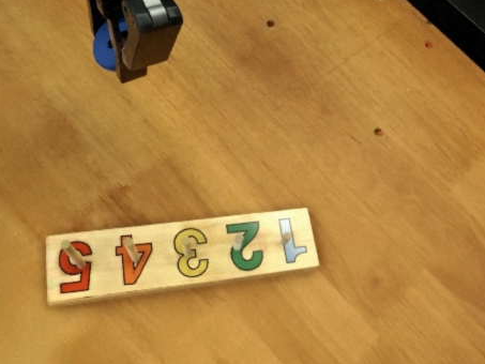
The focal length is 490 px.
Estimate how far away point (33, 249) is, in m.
0.390
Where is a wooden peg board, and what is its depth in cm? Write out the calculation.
Location: (155, 262)
Opposite edges: (46, 272), (313, 238)
Apparent size = sqrt((313 - 46)^2 + (272 - 238)^2) = 269 px
True size ≈ 21.5 cm
Distance = focal length * true size / apparent size = 490 * 21.5 / 269 = 39.2 cm
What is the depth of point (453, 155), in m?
0.482
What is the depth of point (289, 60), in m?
0.492
